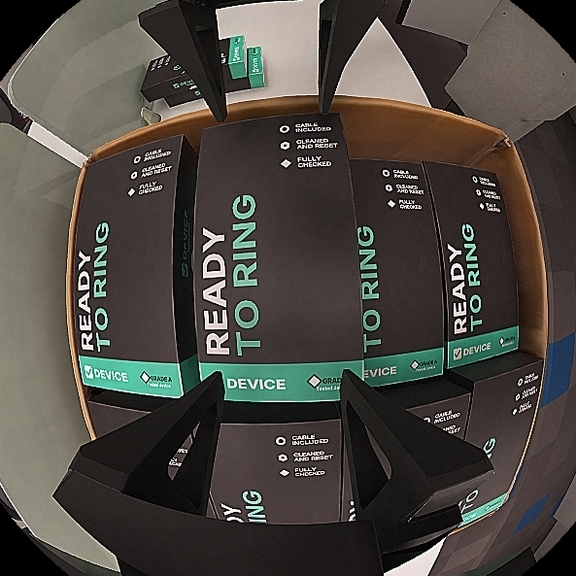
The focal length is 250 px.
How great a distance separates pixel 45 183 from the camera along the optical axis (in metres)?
0.157

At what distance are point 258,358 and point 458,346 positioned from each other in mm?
177

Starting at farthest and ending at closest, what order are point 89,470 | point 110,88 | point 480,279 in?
point 110,88
point 480,279
point 89,470

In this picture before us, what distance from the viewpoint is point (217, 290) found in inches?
5.95

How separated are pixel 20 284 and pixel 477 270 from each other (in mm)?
426

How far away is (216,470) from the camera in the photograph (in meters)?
0.147

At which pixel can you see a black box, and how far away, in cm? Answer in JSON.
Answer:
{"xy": [288, 246], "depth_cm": 14.7}

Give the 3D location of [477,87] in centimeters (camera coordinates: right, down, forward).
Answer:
(35.5, -38.5, 26.5)

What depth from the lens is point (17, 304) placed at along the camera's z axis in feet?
0.424

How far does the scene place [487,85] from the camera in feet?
0.793

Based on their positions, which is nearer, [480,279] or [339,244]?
[339,244]

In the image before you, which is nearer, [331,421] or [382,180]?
[331,421]

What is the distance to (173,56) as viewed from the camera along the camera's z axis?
0.069m

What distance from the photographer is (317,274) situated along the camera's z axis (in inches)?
5.71

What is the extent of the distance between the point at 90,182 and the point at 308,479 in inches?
11.89

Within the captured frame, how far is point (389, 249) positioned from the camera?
19.0 cm

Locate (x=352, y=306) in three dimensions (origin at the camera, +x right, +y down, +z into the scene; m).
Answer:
(0.037, 0.011, 0.142)

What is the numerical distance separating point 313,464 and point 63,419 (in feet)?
0.808
